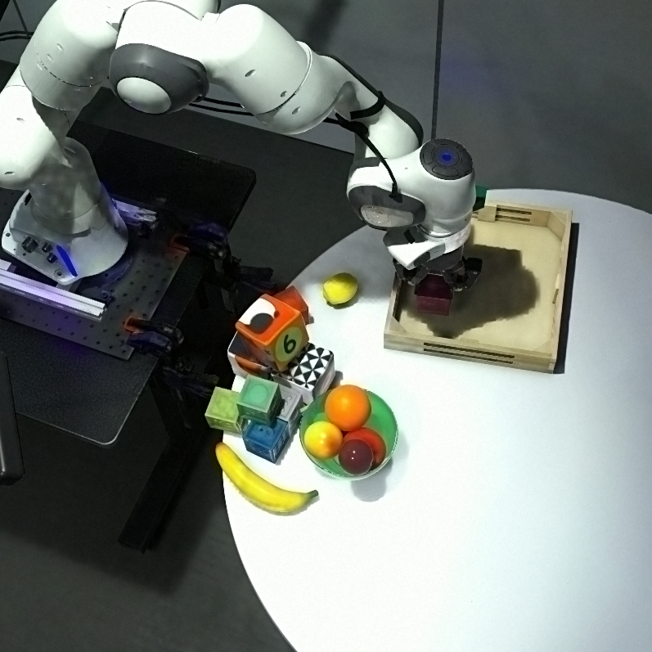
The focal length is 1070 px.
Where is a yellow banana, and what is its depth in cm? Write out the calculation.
Pixel: (294, 501)
Edge pixels: (218, 462), (303, 505)
Size in pixels = sqrt((303 - 218)**2 + (505 - 462)**2) = 95 px
Actual size ~ 15.3 cm
Depth = focal length * actual size / size in pixels = 1070 * 15.3 / 95 = 172.3 cm
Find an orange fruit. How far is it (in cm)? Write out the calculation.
Pixel: (352, 403)
Edge pixels: (324, 407), (371, 407)
Size in pixels = 371 - 324 = 47 px
Actual size ~ 7.1 cm
Depth = focal length * actual size / size in pixels = 1070 * 7.1 / 47 = 161.6 cm
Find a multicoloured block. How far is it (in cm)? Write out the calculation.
Pixel: (265, 325)
Edge pixels: (248, 308), (296, 353)
Size in pixels = sqrt((296 - 248)**2 + (353 - 308)**2) = 66 px
Actual size ~ 10.6 cm
Depth = focal length * actual size / size in pixels = 1070 * 10.6 / 66 = 171.8 cm
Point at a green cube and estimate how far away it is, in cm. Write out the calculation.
Pixel: (256, 402)
Edge pixels: (252, 421), (265, 379)
Size in pixels = sqrt((265 - 252)**2 + (421 - 379)**2) = 44 px
Actual size ~ 7.3 cm
Depth = focal length * actual size / size in pixels = 1070 * 7.3 / 44 = 177.5 cm
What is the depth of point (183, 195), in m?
1.967
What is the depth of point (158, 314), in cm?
184.1
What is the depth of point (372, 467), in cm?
164.5
